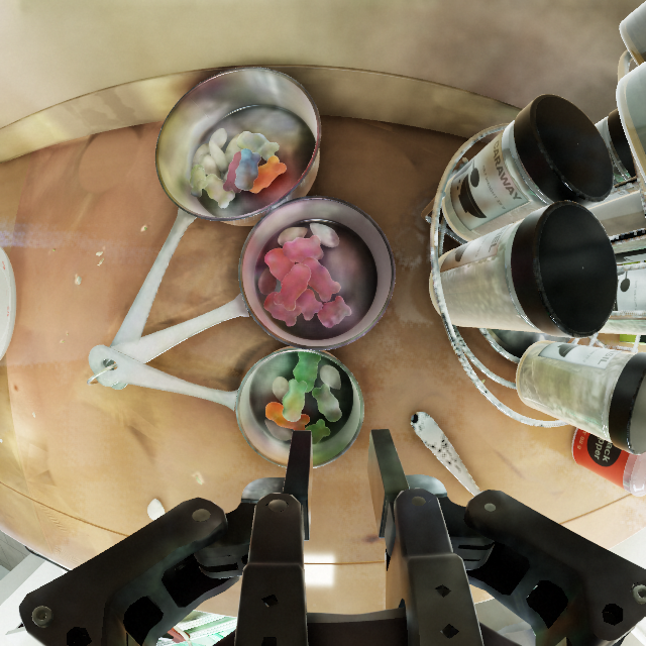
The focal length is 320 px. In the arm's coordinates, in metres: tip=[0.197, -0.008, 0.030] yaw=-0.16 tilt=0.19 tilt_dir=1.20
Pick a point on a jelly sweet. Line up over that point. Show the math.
Jelly sweet: pixel (264, 147)
Spot straight below the gripper: (331, 411)
Error right in the image ≈ -0.039 m
Error up in the image ≈ 0.146 m
Image right, in the arm's axes = (cos(yaw), sin(yaw)) = (cos(-0.16), sin(-0.16)) = (0.987, -0.159)
Image up, in the arm's axes = (-sin(yaw), cos(yaw)) = (0.159, 0.987)
Move = error right × image right + error up × image up = -0.039 × (0.987, -0.159) + 0.146 × (0.159, 0.987) = (-0.015, 0.150) m
Target = tip + move = (0.197, -0.008) + (-0.015, 0.150) = (0.182, 0.142) m
Length of the move = √((-0.015)² + 0.150²) = 0.151 m
Lined up before the move (within 0.02 m)? 0.151 ≥ 0.02, so no
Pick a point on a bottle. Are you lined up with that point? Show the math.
Bottle: pixel (549, 372)
Spot straight below the gripper: (331, 411)
Error right in the image ≈ 0.113 m
Error up in the image ≈ 0.023 m
Image right, in the arm's axes = (cos(yaw), sin(yaw)) = (cos(-0.16), sin(-0.16)) = (0.987, -0.159)
Image up, in the arm's axes = (-sin(yaw), cos(yaw)) = (0.159, 0.987)
Move = error right × image right + error up × image up = 0.113 × (0.987, -0.159) + 0.023 × (0.159, 0.987) = (0.115, 0.005) m
Target = tip + move = (0.197, -0.008) + (0.115, 0.005) = (0.312, -0.003) m
Length of the move = √(0.115² + 0.005²) = 0.115 m
Lined up (within 0.02 m)? 0.115 ≥ 0.02, so no
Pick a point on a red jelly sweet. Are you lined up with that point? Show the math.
Red jelly sweet: pixel (294, 252)
Spot straight below the gripper: (331, 411)
Error right in the image ≈ -0.021 m
Error up in the image ≈ 0.086 m
Image right, in the arm's axes = (cos(yaw), sin(yaw)) = (cos(-0.16), sin(-0.16)) = (0.987, -0.159)
Image up, in the arm's axes = (-sin(yaw), cos(yaw)) = (0.159, 0.987)
Move = error right × image right + error up × image up = -0.021 × (0.987, -0.159) + 0.086 × (0.159, 0.987) = (-0.007, 0.088) m
Target = tip + move = (0.197, -0.008) + (-0.007, 0.088) = (0.190, 0.080) m
Length of the move = √((-0.007)² + 0.088²) = 0.088 m
Lined up (within 0.02 m)? 0.088 ≥ 0.02, so no
